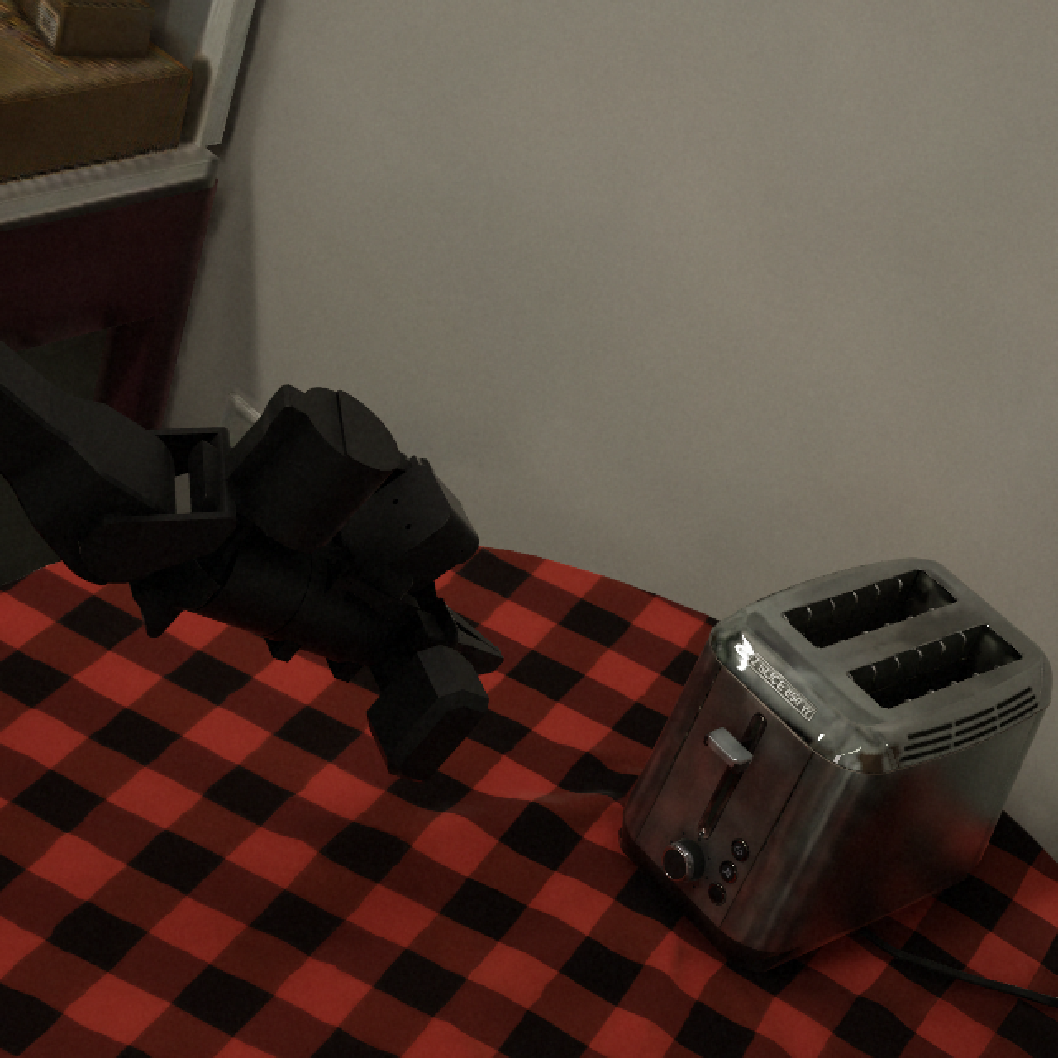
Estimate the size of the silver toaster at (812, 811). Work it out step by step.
Actual span ≈ 29.0 cm
Edges: (737, 965), (936, 562)
Apparent span = √((936 − 737)² + (965 − 562)²) = 449 px
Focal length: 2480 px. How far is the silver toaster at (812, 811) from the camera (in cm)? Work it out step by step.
Distance from the camera = focal length × actual span / apparent span = 2480 × 29.0 / 449 = 160.2 cm
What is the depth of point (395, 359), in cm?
214.5
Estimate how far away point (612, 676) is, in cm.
172.9
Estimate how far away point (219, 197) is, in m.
2.249
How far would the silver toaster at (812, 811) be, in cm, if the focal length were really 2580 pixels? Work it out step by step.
Distance from the camera = focal length × actual span / apparent span = 2580 × 29.0 / 449 = 166.6 cm
